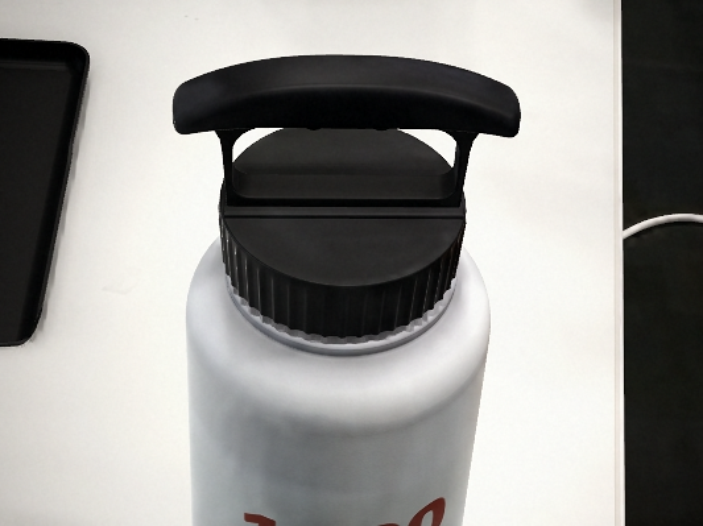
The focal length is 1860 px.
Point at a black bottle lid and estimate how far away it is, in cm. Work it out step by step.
Position in the image: (327, 261)
Edge pixels: (346, 54), (346, 337)
Size in pixels = 337 - 54 = 283 px
Actual size ~ 7.8 cm
Distance from the camera = focal length * actual size / size in pixels = 1860 * 7.8 / 283 = 51.3 cm
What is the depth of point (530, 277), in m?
0.841
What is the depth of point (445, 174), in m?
0.522
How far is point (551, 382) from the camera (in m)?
0.797
